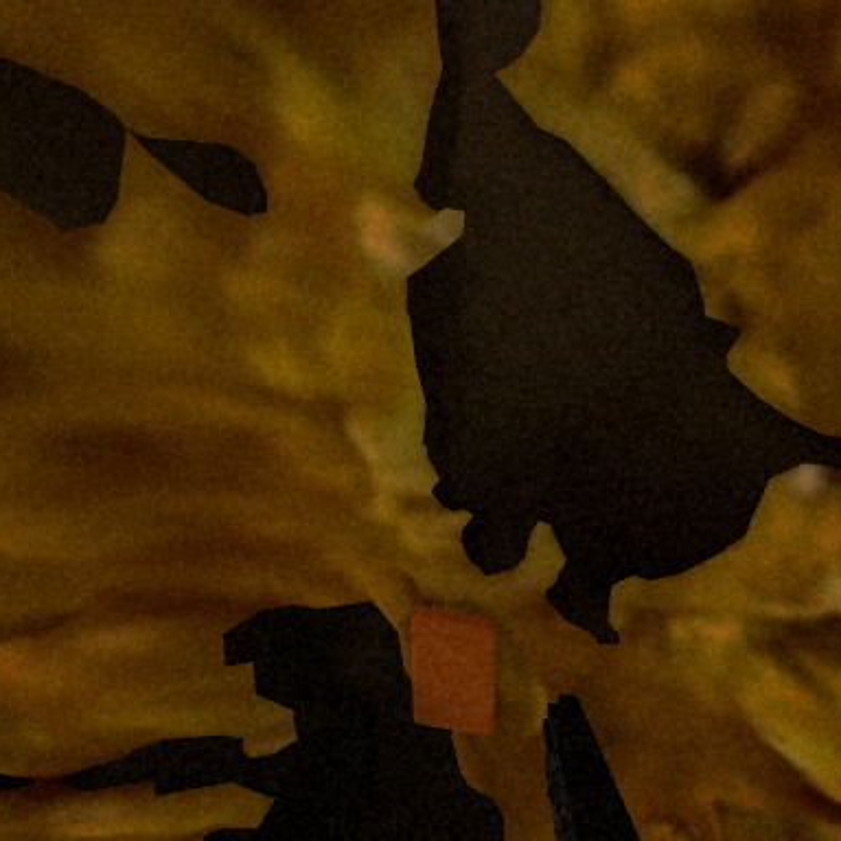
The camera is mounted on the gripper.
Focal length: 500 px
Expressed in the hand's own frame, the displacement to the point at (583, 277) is 2.6 cm right, 8.9 cm up and 1.4 cm forward.
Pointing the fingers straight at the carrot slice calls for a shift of 0.5 cm left and 0.8 cm up.
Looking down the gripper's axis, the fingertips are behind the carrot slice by 1.8 cm.
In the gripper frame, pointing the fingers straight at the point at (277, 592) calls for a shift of 4.1 cm left and 2.1 cm up.
